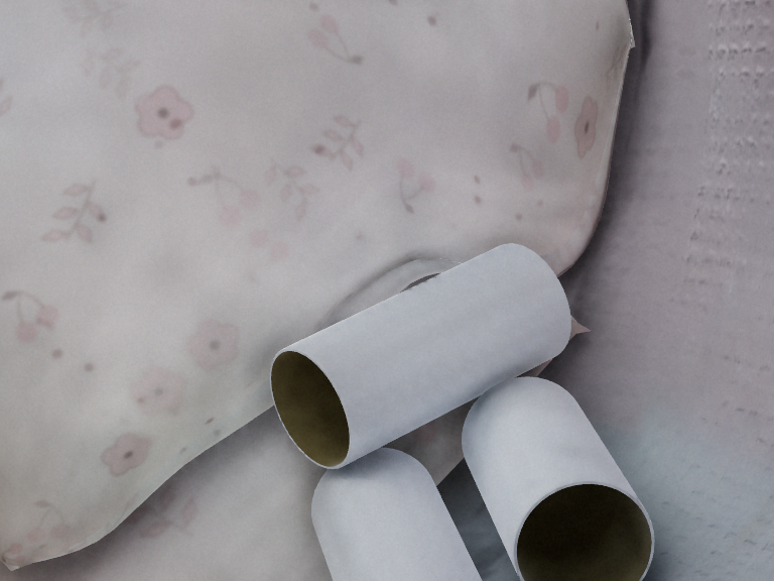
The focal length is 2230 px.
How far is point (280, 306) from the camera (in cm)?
76.2
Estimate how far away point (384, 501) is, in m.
0.721
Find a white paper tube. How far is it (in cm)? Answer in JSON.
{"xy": [533, 474], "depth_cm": 69.0}
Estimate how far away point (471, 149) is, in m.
0.804
